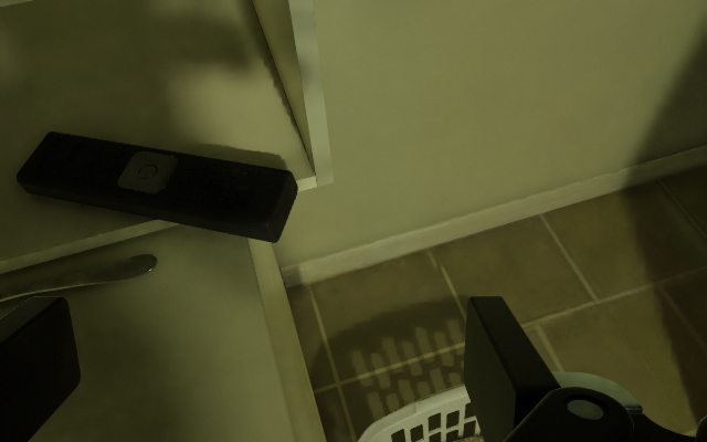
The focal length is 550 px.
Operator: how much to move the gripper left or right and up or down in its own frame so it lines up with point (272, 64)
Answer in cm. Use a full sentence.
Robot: The gripper should go 5.3 centimetres to the left and 6.0 centimetres up.
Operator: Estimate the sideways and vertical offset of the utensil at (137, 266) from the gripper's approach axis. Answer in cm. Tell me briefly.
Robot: You'd move 13.2 centimetres to the left and 7.6 centimetres down.
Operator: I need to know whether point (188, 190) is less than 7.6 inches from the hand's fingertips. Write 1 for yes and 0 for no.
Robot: 0
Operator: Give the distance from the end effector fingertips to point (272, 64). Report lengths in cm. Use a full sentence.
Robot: The gap from the gripper tips to point (272, 64) is around 38.6 centimetres.
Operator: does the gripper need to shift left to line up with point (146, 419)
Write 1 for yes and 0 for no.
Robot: 1
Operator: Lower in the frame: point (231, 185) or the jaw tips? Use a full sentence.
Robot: In the frame, the jaw tips appear lower than point (231, 185).
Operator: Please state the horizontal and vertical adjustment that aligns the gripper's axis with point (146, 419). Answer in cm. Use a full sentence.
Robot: The gripper should go 10.4 centimetres to the left and 14.2 centimetres down.
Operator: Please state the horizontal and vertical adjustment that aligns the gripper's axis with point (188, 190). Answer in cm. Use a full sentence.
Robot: The gripper should go 9.4 centimetres to the left and 2.3 centimetres down.
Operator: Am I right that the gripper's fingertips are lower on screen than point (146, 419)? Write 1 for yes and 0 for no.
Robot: 0.
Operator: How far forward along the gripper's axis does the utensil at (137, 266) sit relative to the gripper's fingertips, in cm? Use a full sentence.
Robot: Depth-wise, along the approach, the utensil at (137, 266) lies in front of the fingers by 23.7 centimetres.
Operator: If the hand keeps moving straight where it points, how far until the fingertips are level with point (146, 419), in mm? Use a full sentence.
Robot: Along the gripper's pointing direction, point (146, 419) lies ahead of the fingertips by 159 millimetres.
